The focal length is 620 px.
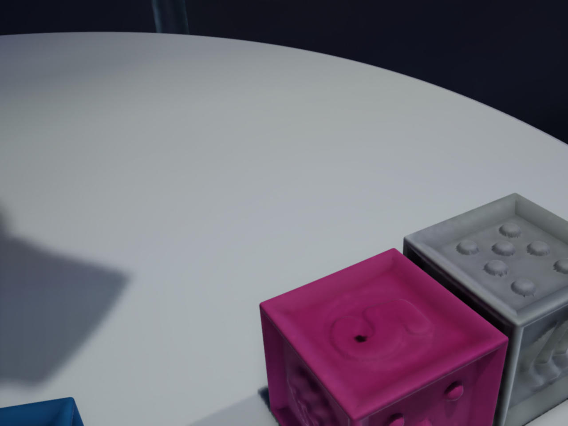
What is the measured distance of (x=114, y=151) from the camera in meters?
0.41

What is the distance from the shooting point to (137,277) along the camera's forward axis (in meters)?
0.30

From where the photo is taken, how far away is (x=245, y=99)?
47.6 cm

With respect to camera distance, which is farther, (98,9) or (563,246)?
(98,9)

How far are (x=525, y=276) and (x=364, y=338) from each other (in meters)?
0.06

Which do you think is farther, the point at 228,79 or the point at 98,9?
the point at 98,9

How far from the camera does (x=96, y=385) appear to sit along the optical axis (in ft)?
0.80

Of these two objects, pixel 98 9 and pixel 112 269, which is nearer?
pixel 112 269

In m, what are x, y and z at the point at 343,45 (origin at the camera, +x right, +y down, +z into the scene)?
(0.112, -0.314, 1.168)

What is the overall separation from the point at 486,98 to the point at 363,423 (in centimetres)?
140.2

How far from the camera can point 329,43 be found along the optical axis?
1149 millimetres

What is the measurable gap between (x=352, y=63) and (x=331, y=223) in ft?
0.80

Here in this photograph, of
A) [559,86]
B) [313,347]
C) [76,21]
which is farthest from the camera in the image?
[559,86]

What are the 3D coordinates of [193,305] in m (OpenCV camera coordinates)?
(-0.040, 0.041, 0.280)

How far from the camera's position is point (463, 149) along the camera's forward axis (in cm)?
38.8

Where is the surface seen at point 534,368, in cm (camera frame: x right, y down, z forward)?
(8.3, 5.1, 20.6)

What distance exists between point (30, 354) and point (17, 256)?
0.251 feet

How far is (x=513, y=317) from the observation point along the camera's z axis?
0.18 meters

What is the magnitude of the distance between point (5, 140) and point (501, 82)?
125.9cm

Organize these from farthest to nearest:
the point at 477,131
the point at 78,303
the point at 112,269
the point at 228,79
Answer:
the point at 228,79 → the point at 477,131 → the point at 112,269 → the point at 78,303

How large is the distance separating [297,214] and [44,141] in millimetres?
205

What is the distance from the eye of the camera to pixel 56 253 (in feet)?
1.05

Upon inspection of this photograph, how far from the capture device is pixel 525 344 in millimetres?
197
